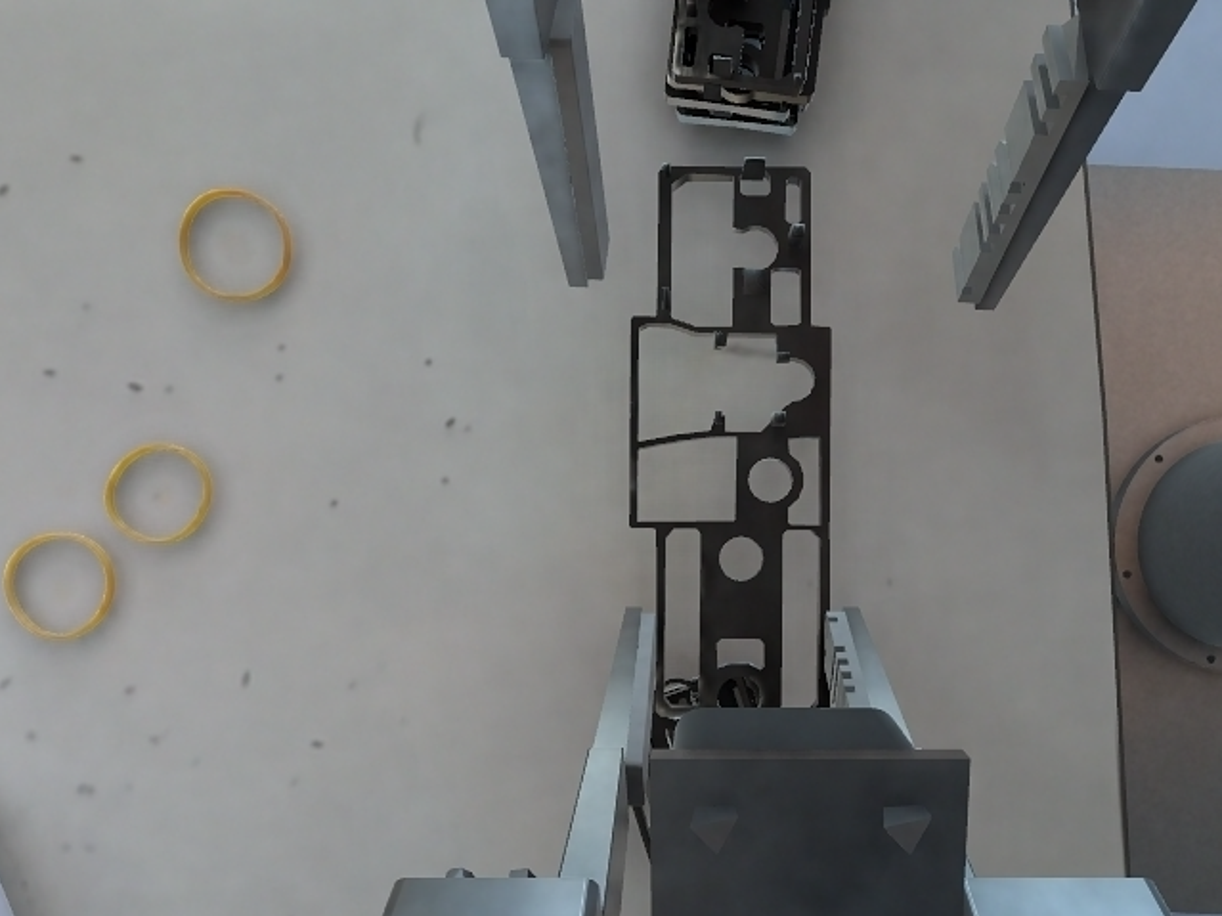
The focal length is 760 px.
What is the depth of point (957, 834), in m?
0.065
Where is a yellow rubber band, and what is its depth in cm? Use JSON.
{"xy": [289, 243], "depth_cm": 21.5}
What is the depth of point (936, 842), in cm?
6.5
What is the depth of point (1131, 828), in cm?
58.1
